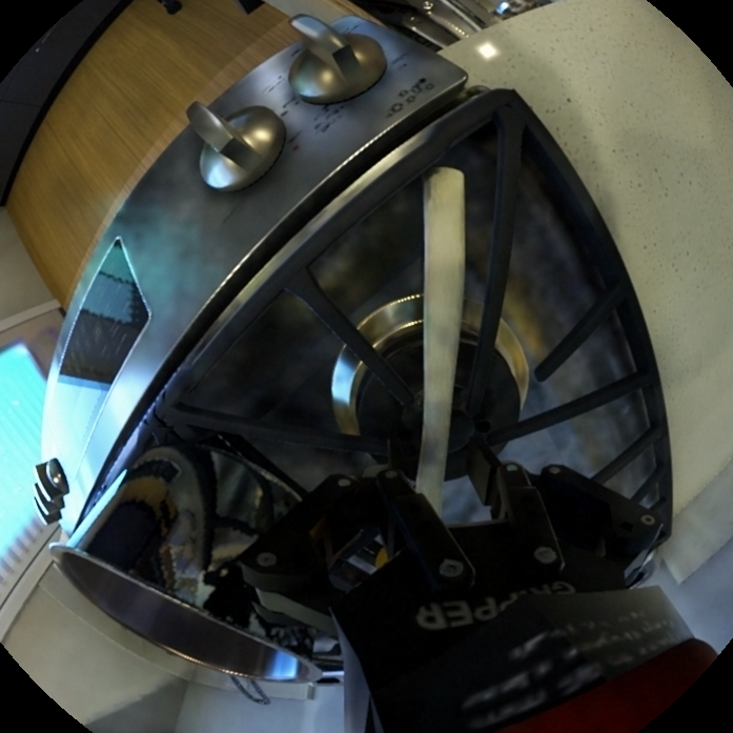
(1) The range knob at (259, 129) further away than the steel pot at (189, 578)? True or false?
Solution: true
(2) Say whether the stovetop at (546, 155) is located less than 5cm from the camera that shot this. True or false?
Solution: false
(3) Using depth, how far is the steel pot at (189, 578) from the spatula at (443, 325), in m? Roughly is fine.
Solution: As the crow flies, the steel pot at (189, 578) to the spatula at (443, 325) is 0.16m.
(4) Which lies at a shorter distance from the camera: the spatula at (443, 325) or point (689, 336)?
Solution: Between the spatula at (443, 325) and point (689, 336), the one closer to the camera is the spatula at (443, 325).
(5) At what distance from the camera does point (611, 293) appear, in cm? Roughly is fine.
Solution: Point (611, 293) is at a depth of 13cm.
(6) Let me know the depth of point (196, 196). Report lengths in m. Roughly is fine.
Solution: The range from the camera to point (196, 196) is 0.15m.
